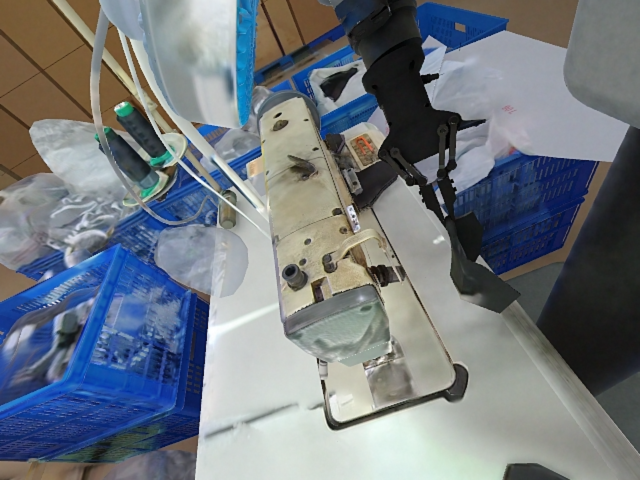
Tell me the distance from the viewpoint to the translucent bag at (189,252). Use cm.
About 54.5 centimeters.
Which one is closer to the lens, the sewing machine at (317,226) or the black thread cone at (127,117), in this image?
The sewing machine.
The blue crate at (492,229) — depth? Use cm.
About 91.3 centimeters.
What's the z-distance of the spot at pixel (351,75) from the camera? Use cm.
About 152.9 centimeters.
If I'm looking through this camera, how far away is the spot at pixel (564,313)? Use cm.
About 36.7 centimeters.
